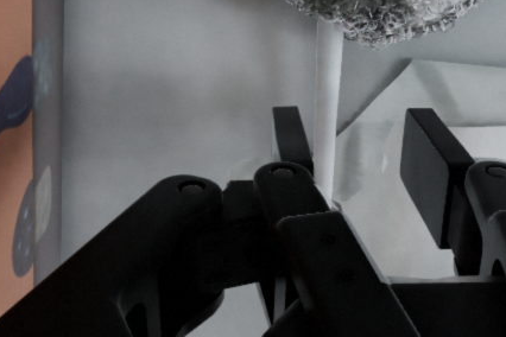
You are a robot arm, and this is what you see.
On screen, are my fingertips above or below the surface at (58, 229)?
In the frame, the fingertips are above the surface at (58, 229).
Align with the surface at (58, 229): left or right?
Hmm, left.
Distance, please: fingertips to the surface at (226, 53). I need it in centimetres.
About 6.2 cm straight-line.
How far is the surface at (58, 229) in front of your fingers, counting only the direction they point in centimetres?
I'd say 4.4 cm.
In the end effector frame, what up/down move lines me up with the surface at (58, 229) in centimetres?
Target offset 5.7 cm down.
